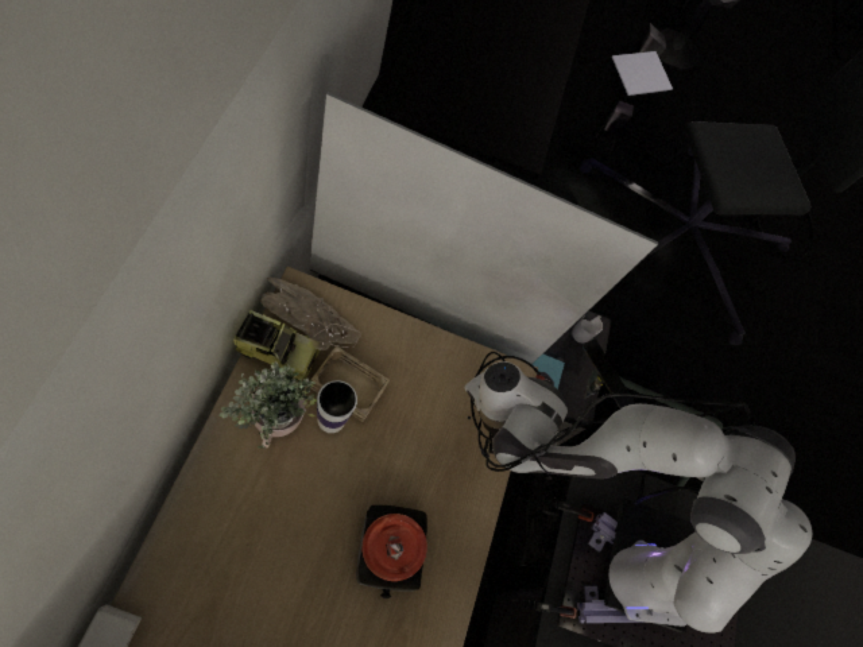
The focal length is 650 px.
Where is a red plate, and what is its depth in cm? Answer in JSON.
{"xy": [397, 572], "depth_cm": 140.9}
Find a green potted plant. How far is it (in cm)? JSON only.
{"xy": [285, 398], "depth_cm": 146.9}
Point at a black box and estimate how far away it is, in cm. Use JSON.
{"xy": [375, 511], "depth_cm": 147.4}
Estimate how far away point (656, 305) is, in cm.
294.3
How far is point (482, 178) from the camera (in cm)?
132.2
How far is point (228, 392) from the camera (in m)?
1.579
